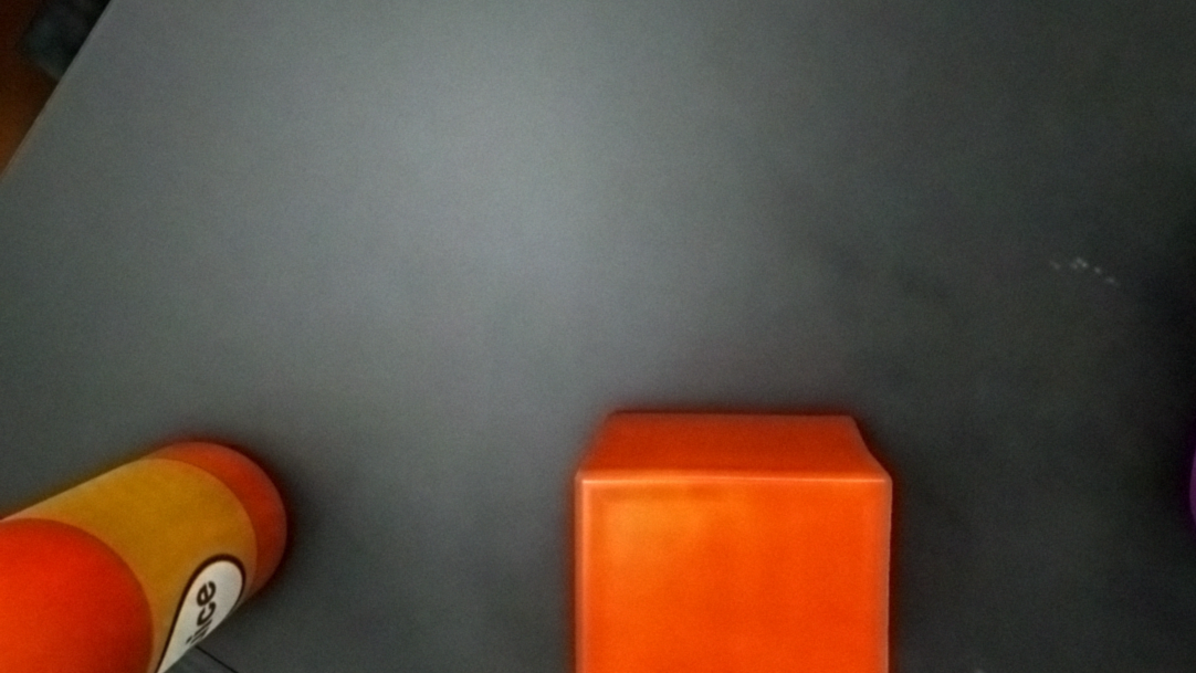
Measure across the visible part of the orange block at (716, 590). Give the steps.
True size ≈ 4.6 cm
Edge pixels: (574, 590), (888, 590)
Size in pixels = 888 − 574 = 314 px
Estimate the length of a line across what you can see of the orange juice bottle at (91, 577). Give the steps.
True size ≈ 3.1 cm
Edge pixels: (33, 505), (166, 669)
Size in pixels = √((166 − 33)² + (669 − 505)²) = 211 px
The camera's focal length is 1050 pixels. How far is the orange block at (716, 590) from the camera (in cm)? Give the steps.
Distance from the camera = focal length × true size ÷ size in pixels = 1050 × 4.6 ÷ 314 = 15.4 cm
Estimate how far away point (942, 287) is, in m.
0.20
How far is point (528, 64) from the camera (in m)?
0.19
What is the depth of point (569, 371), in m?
0.20
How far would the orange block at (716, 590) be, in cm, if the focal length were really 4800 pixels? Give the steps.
Distance from the camera = focal length × true size ÷ size in pixels = 4800 × 4.6 ÷ 314 = 70.3 cm
